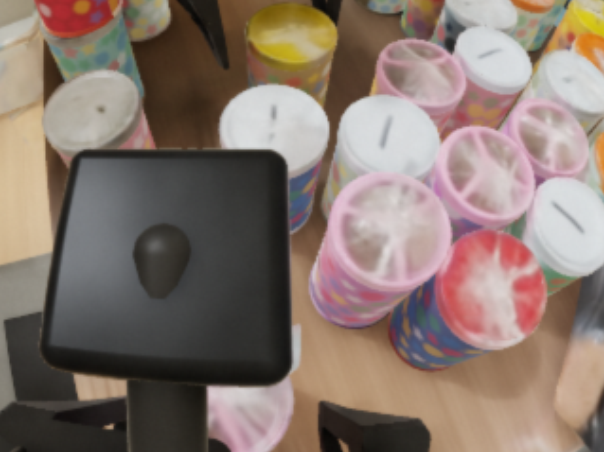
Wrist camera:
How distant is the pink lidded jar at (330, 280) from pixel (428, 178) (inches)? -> 3
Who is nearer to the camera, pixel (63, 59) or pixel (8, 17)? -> pixel (63, 59)
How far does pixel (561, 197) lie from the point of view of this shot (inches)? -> 10
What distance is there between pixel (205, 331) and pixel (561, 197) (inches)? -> 10
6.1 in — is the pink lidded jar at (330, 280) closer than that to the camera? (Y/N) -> N.
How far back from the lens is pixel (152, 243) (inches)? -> 3
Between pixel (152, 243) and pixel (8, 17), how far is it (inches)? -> 72
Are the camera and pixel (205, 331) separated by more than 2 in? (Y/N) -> Y.
